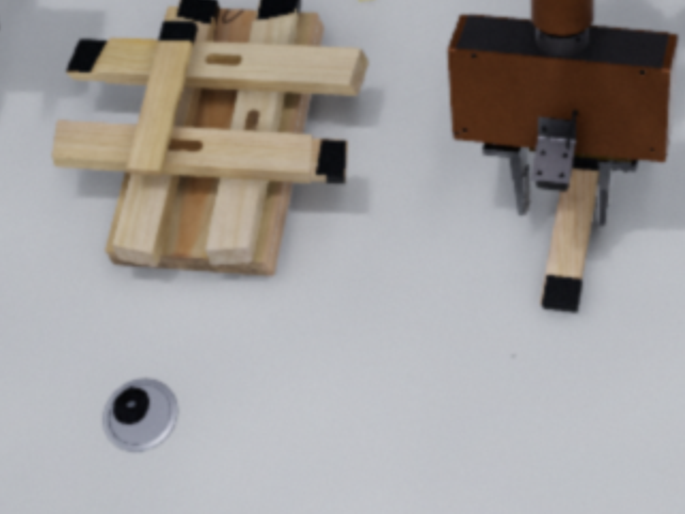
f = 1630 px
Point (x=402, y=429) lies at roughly 1.22 m from the camera.
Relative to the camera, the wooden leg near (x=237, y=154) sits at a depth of 1.26 m.
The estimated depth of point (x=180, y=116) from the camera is 1.32 m.
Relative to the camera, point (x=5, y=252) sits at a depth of 1.35 m.
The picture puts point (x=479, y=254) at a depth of 1.27 m.
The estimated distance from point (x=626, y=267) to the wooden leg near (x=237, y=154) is 0.31 m.
